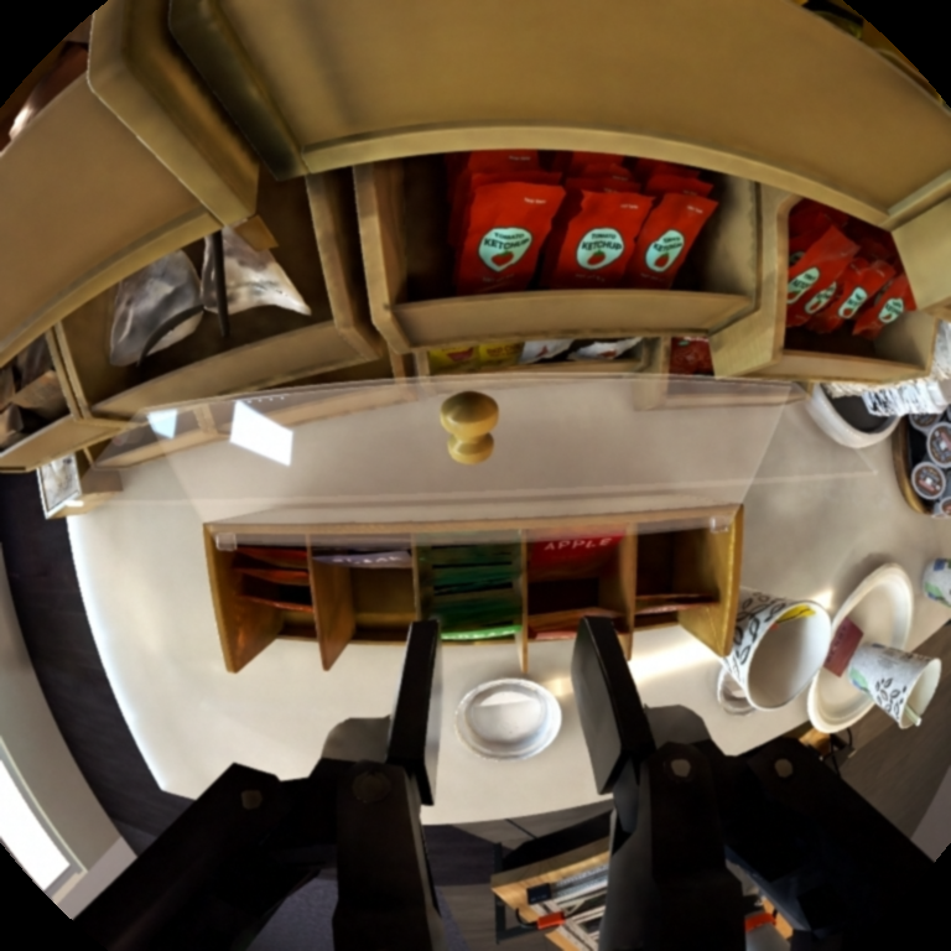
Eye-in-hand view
[request] Which direction and how far sideways to align the fingertips with pixel (826,395)? In centimeters, please. No need to be exact. Format: JSON Count left as positive.
[reply] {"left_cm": -34}
[request] Is pixel (406,202) left or right of the gripper, and by how much? In centimeters, please. No need to be exact. Format: JSON Count left as positive.
[reply] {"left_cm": 5}
[request] How far ahead along the tool axis is pixel (406,202) from the TCP? In centimeters, please. No need to be exact. Format: JSON
[reply] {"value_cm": 16}
[request] Please estimate how far the white lid @ (499,716) lies ahead of the gripper tips along its pointing axis. In centimeters, please. No need to be exact. Format: JSON
[reply] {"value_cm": 15}
[request] Is the target, pixel (258,629), left or right of where the fingers are? Format: JSON
[reply] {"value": "left"}
